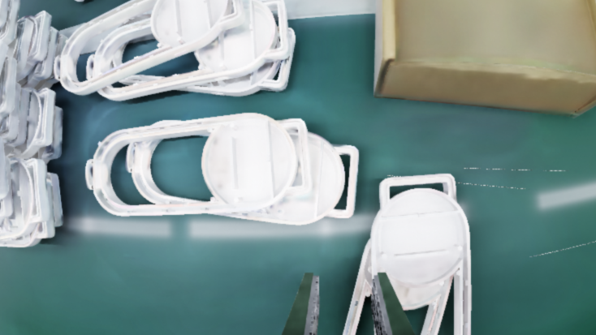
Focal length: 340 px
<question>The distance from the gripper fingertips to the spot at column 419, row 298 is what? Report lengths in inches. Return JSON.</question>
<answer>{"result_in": 2.8}</answer>
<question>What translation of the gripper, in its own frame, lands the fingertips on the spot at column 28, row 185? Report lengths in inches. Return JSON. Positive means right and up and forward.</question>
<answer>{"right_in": -9.8, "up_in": 1.8, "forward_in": 0.8}</answer>
